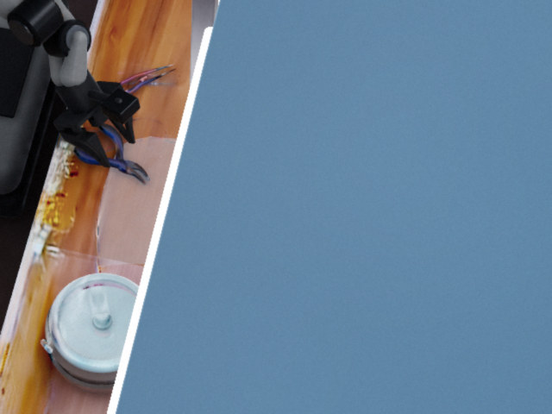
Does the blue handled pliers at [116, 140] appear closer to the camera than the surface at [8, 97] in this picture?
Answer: Yes
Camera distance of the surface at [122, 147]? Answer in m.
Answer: Its depth is about 2.50 m.
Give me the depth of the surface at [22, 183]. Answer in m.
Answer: The camera is 3.19 m from the surface at [22, 183].
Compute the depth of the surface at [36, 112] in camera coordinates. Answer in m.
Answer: Approximately 3.20 m.
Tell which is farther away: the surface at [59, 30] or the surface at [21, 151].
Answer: The surface at [21, 151] sits farther back.
